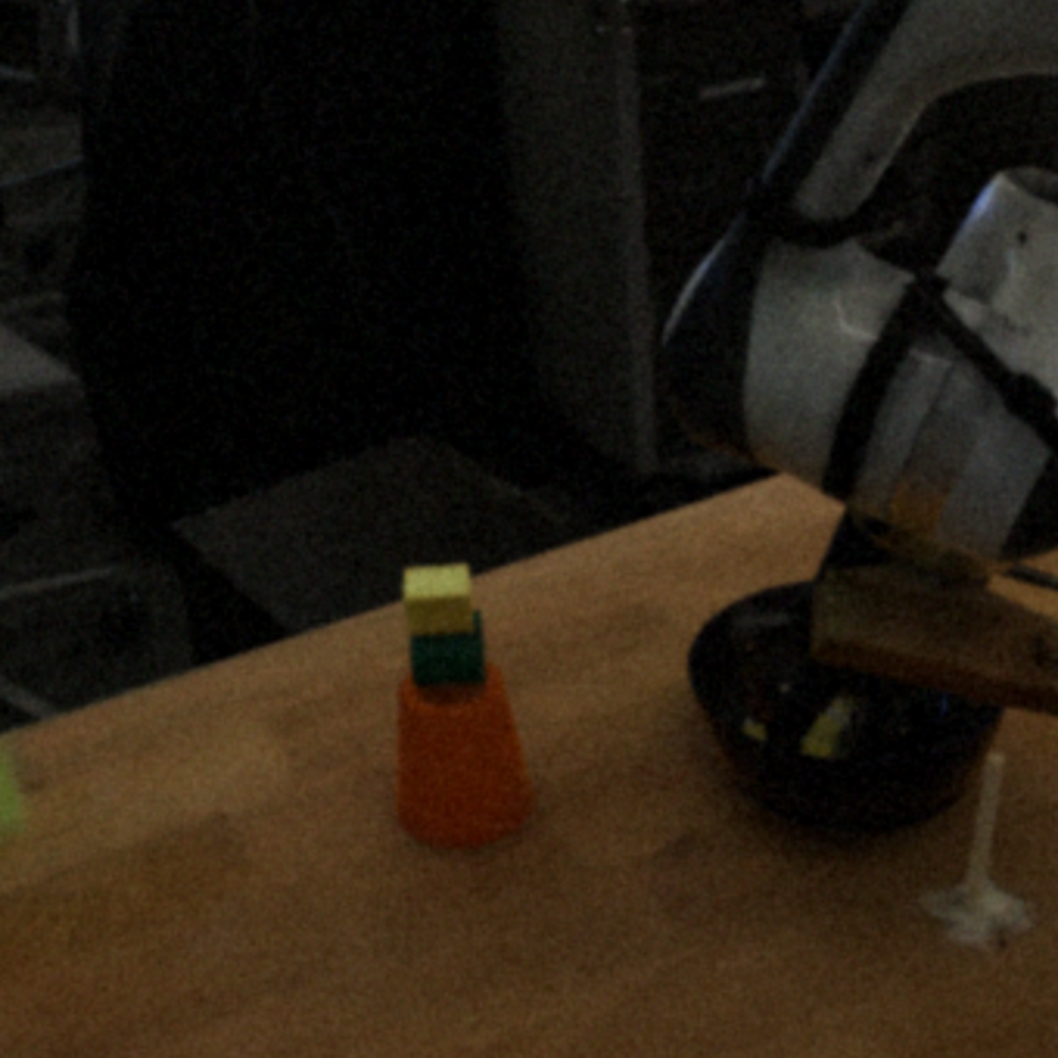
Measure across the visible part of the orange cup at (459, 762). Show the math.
Actual size ≈ 9.0 cm
Edges: (451, 688), (470, 848)
Apparent size = sqrt((470 - 451)^2 + (848 - 688)^2) = 161 px
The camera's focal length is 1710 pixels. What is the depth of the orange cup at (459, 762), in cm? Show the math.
Distance from the camera = focal length * actual size / apparent size = 1710 * 9.0 / 161 = 95.6 cm
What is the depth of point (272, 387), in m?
2.586
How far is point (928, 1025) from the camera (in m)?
0.781
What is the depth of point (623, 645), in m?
1.078
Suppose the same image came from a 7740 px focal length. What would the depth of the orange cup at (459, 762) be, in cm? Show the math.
Distance from the camera = focal length * actual size / apparent size = 7740 * 9.0 / 161 = 432.7 cm
